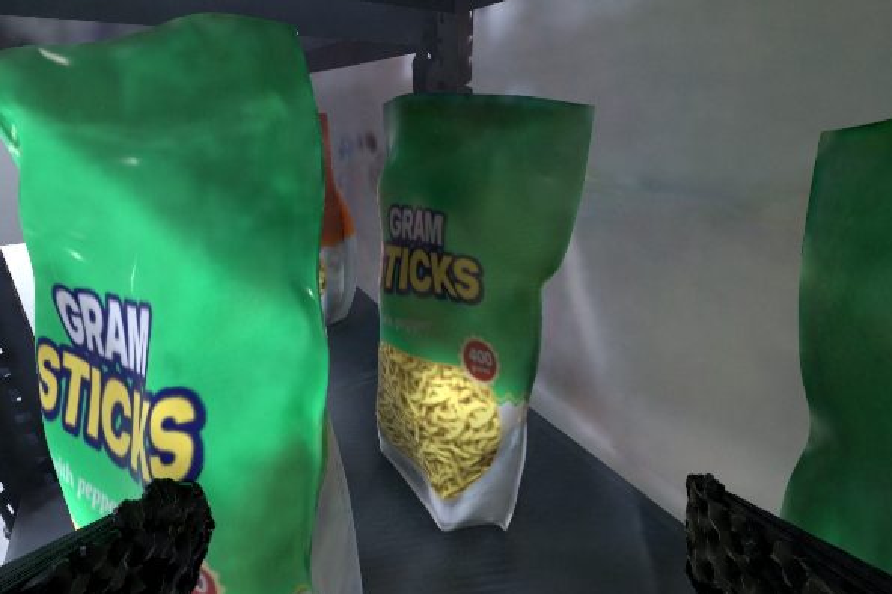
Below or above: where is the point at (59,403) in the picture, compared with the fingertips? Above
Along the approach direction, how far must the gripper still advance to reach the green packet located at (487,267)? 15.8 cm
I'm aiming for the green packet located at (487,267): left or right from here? Right
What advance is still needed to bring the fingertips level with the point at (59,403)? 8.5 cm
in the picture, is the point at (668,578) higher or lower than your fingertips Lower
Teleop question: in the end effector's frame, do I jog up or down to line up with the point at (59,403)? Down
